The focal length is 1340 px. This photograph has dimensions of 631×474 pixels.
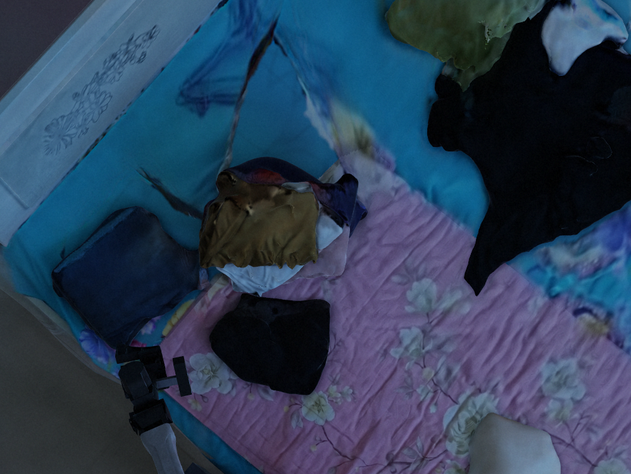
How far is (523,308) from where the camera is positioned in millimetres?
3202

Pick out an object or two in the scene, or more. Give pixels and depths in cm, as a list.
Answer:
- black garment (293,347): 312.7 cm
- small white garment (566,35): 330.3 cm
- folded dark blue jeans (136,289): 314.7 cm
- olive-brown garment (257,220): 301.4 cm

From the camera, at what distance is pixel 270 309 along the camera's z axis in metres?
3.171

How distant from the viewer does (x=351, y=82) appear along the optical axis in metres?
3.302

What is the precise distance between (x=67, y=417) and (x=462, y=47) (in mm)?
1450

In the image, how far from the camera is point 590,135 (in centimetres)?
325.7

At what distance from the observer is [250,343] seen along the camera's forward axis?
312.2 cm

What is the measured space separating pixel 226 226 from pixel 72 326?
484mm

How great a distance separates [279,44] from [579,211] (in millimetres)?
843

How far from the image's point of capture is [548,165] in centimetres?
324.6

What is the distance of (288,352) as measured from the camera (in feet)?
10.259

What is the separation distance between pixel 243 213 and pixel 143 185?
0.359 metres

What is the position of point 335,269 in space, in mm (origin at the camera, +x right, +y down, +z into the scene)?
(46, 76, 3124)

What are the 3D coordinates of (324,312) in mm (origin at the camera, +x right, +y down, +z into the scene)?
(21, 177, 3163)

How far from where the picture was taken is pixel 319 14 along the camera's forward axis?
10.954ft
